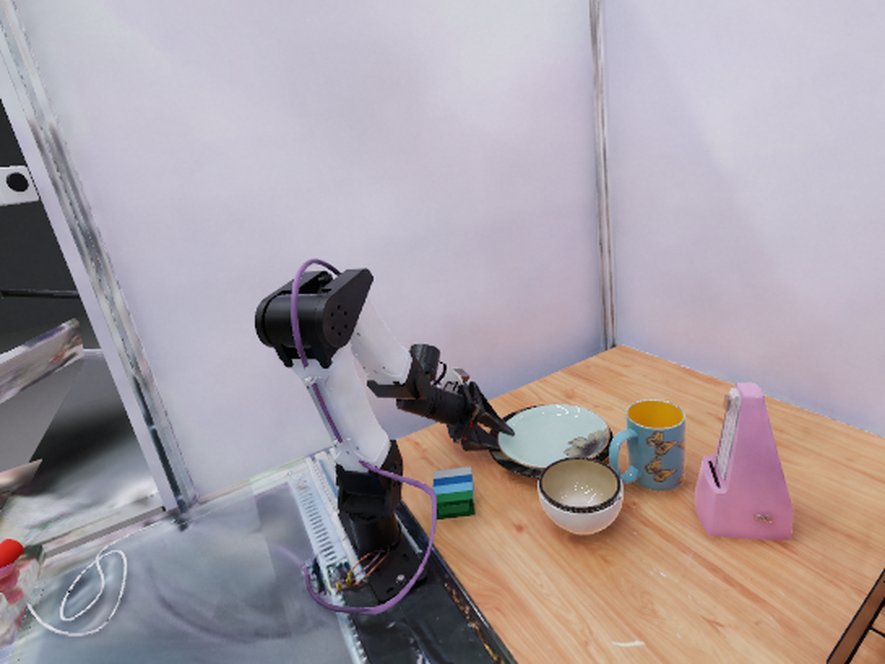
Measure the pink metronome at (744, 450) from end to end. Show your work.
Physical span ≈ 20.8 cm
Endpoints: (744, 383), (744, 538)
Span in the image = 538 - 383 = 155 px
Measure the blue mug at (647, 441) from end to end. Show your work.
Physical span ≈ 13.6 cm
Endpoints: (647, 399), (647, 488)
Span in the image = 488 - 399 = 89 px
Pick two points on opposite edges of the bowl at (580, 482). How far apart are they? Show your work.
Physical span ≈ 11.3 cm
Endpoints: (539, 484), (620, 484)
Span in the image = 620 - 539 = 81 px
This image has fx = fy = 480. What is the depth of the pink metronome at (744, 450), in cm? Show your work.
Distance = focal length × physical span / span in the image = 480 × 20.8 / 155 = 64.4 cm
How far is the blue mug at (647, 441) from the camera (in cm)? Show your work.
Distance = focal length × physical span / span in the image = 480 × 13.6 / 89 = 73.3 cm
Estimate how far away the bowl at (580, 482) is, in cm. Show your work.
Distance = focal length × physical span / span in the image = 480 × 11.3 / 81 = 67.0 cm
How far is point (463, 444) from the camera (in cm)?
84.0
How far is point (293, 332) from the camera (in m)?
0.505
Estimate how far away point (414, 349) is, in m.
0.851
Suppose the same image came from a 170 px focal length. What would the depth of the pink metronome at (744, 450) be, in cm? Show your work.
Distance = focal length × physical span / span in the image = 170 × 20.8 / 155 = 22.8 cm
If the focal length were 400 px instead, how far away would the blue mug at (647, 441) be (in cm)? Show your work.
Distance = focal length × physical span / span in the image = 400 × 13.6 / 89 = 61.1 cm
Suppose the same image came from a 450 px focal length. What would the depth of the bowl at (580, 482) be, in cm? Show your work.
Distance = focal length × physical span / span in the image = 450 × 11.3 / 81 = 62.8 cm
